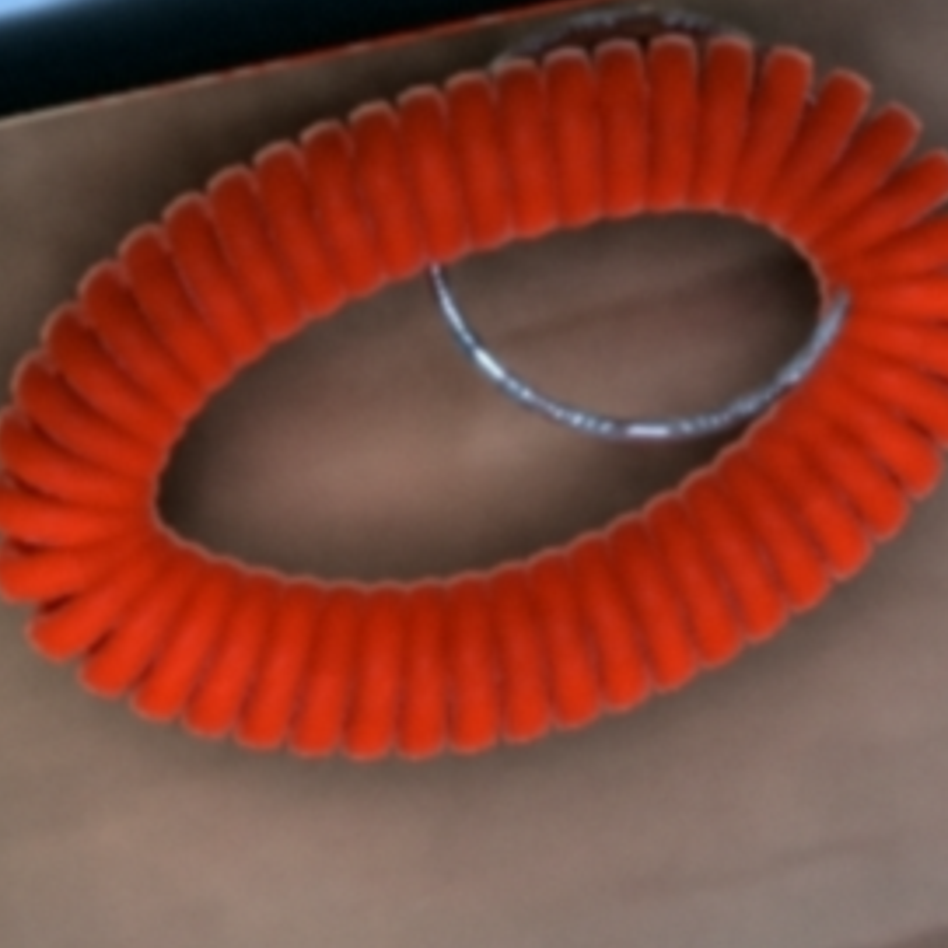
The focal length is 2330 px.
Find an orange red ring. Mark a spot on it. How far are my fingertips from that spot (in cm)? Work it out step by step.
Where the fingertips would meet: pixel (508, 802), depth: about 11.2 cm
Orange red ring: pixel (145, 613), depth: about 13.5 cm
Forward = object depth - fingertip depth = 13.5 - 11.2 = 2.3 cm
Right of the fingertips: about -2.0 cm
Down from the fingertips: about -0.5 cm
Distance = sqrt(forward^2 + right^2 + down^2) = sqrt(2.3^2 + (-2.0)^2 + (-0.5)^2) = 3.1 cm
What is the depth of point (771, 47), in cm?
14.5
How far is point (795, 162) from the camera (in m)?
0.134
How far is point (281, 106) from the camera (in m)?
0.145
